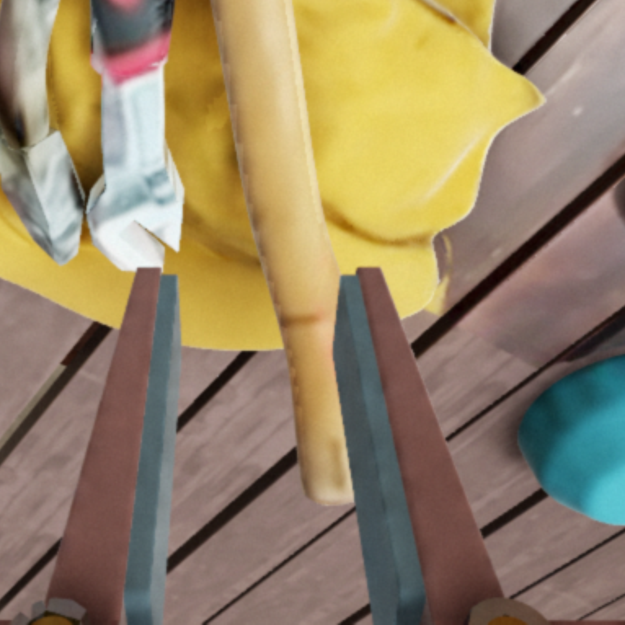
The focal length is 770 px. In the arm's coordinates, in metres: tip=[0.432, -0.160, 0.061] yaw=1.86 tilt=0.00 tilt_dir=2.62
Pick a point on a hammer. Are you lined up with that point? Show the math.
Hammer: pixel (242, 20)
Spot straight below the gripper: (247, 101)
Gap right in the picture ≈ -0.002 m
Gap up in the picture ≈ 0.022 m
Picture right, in the arm's axes = (cos(yaw), sin(yaw)) = (cos(1.86), sin(1.86)) = (-0.285, 0.958)
Picture up, in the arm's axes = (-sin(yaw), cos(yaw)) = (-0.958, -0.285)
Move = gap right · picture right + gap up · picture up = -0.002 · (-0.285, 0.958) + 0.022 · (-0.958, -0.285) = (-0.021, -0.008) m
Target = tip + move = (0.432, -0.160) + (-0.021, -0.008) = (0.411, -0.168) m
Length of the move = √((-0.021)² + (-0.008)²) = 0.022 m
Lined up (within 0.02 m)? 0.022 ≥ 0.02, so no
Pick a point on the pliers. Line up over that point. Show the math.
Pliers: pixel (23, 155)
Spot straight below the gripper: (247, 101)
Gap right in the picture ≈ -0.068 m
Gap up in the picture ≈ -0.024 m
Picture right, in the arm's axes = (cos(yaw), sin(yaw)) = (cos(1.86), sin(1.86)) = (-0.285, 0.958)
Picture up, in the arm's axes = (-sin(yaw), cos(yaw)) = (-0.958, -0.285)
Move = gap right · picture right + gap up · picture up = -0.068 · (-0.285, 0.958) + (-0.024) · (-0.958, -0.285) = (0.042, -0.058) m
Target = tip + move = (0.432, -0.160) + (0.042, -0.058) = (0.474, -0.218) m
Length of the move = √(0.042² + (-0.058)²) = 0.072 m
Lined up to begin with (within 0.02 m)? 0.072 ≥ 0.02, so no
